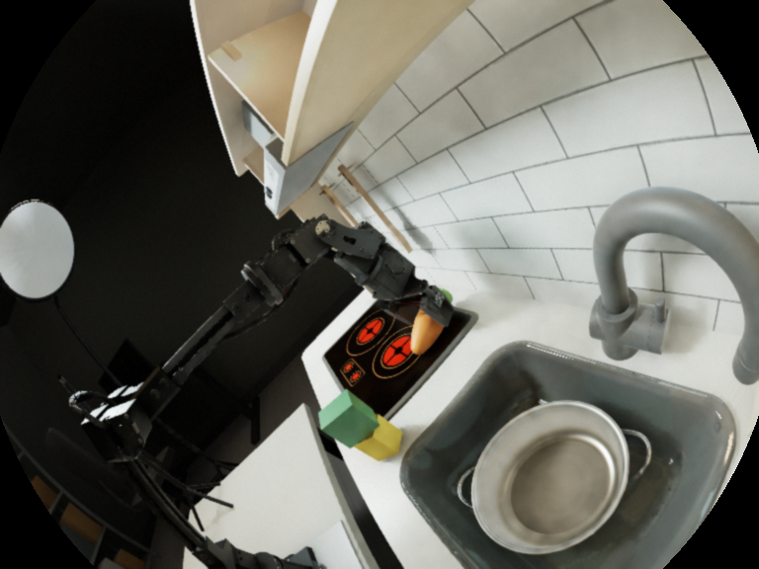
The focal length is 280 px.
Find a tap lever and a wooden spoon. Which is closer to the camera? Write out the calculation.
Tap lever: pixel (658, 321), depth ≈ 11.1 cm
Wooden spoon: pixel (405, 245), depth ≈ 36.4 cm
Compare the depths: 11.1 < 36.4
Closer to the camera: tap lever
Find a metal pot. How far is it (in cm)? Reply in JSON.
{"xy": [548, 481], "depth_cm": 16.3}
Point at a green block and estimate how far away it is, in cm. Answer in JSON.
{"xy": [354, 416], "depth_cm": 21.8}
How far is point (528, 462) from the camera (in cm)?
19.2
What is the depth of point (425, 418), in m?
0.251
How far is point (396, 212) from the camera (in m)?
0.369
